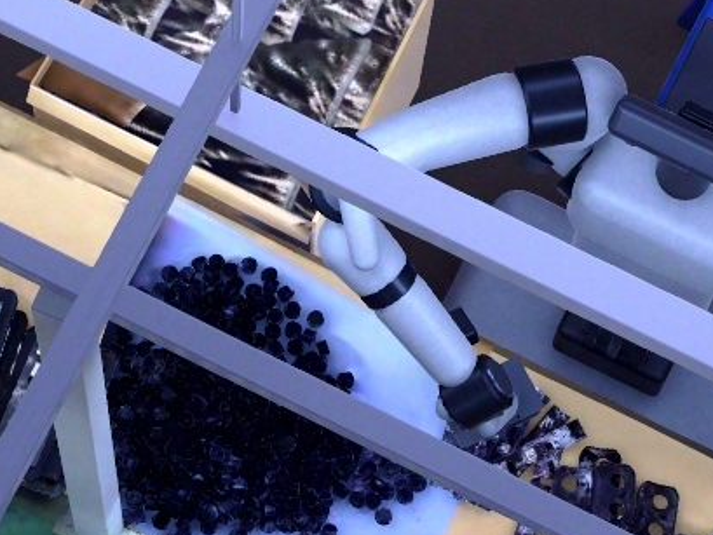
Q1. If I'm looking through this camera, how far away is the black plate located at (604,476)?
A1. ~13.4 ft

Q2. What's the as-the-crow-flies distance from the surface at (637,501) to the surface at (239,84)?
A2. ~3.6 ft

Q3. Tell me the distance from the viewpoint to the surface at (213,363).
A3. ~9.9 ft

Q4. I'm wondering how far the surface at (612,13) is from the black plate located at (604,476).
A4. ~3.8 ft

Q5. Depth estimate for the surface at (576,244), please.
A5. ~12.8 ft

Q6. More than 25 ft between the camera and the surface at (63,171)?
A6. no

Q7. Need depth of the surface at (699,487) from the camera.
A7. ~13.5 ft

